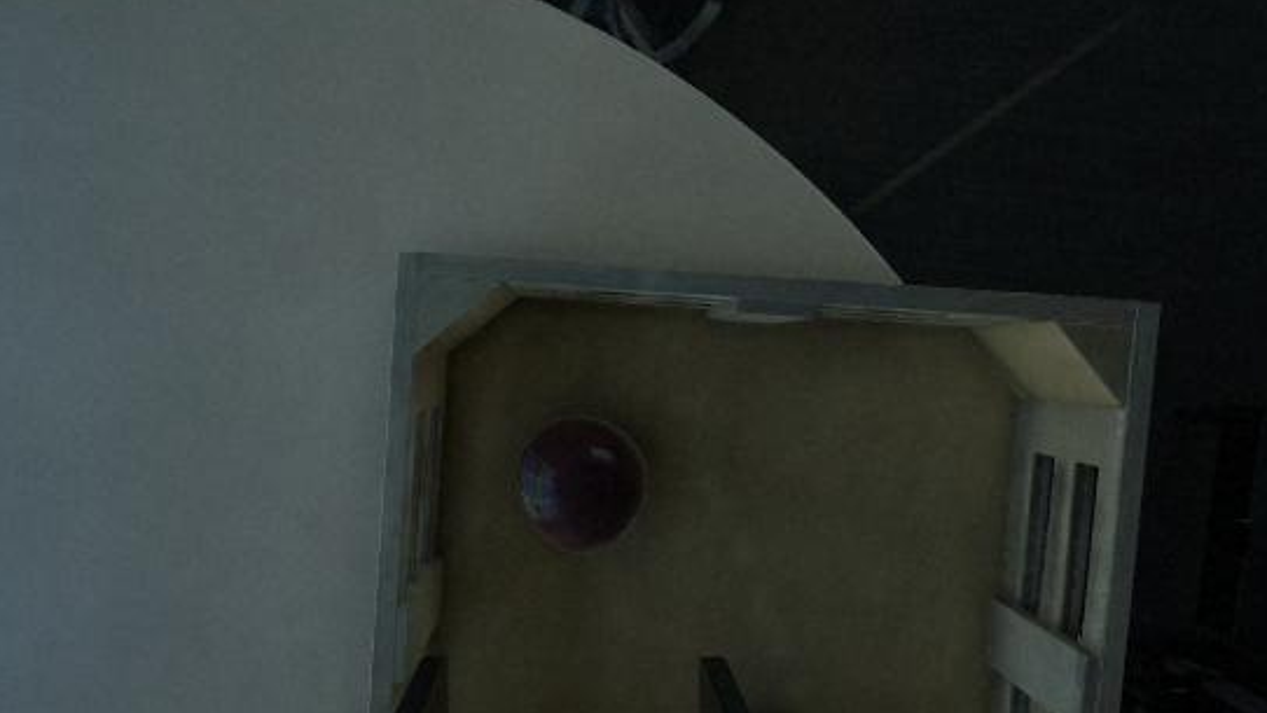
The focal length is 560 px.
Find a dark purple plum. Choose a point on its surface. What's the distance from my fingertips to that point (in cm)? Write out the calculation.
Where the fingertips would meet: pixel (573, 666), depth ≈ 15.9 cm
Dark purple plum: pixel (562, 466), depth ≈ 21.1 cm
Ahead = object depth - fingertip depth = 21.1 - 15.9 = 5.2 cm
Right of the fingertips ≈ -0.5 cm
Down from the fingertips ≈ -4.8 cm
Straight-line distance = sqrt(ahead^2 + right^2 + down^2) = sqrt(5.2^2 + (-0.5)^2 + (-4.8)^2) = 7.1 cm
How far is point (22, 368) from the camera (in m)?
0.267
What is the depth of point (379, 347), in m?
0.265
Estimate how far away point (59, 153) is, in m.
0.264
